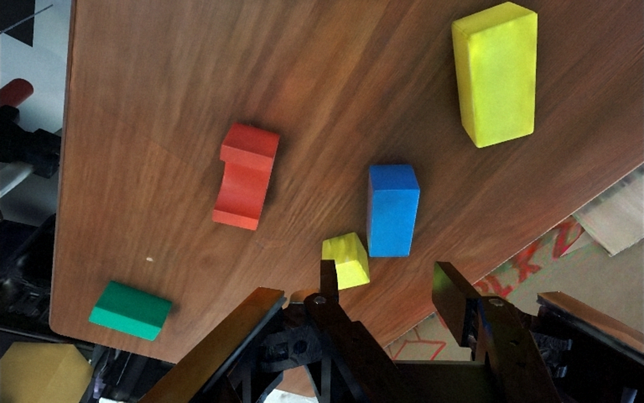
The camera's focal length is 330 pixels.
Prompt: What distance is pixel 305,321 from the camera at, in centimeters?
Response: roughly 11.4 cm

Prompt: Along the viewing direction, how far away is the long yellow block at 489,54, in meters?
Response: roughly 0.151 m

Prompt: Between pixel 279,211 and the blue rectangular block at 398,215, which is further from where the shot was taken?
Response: pixel 279,211

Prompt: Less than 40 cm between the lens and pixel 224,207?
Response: yes

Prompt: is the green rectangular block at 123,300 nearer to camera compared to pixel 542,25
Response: no

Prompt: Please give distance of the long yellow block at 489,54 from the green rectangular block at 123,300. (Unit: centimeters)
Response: roughly 33.7 cm

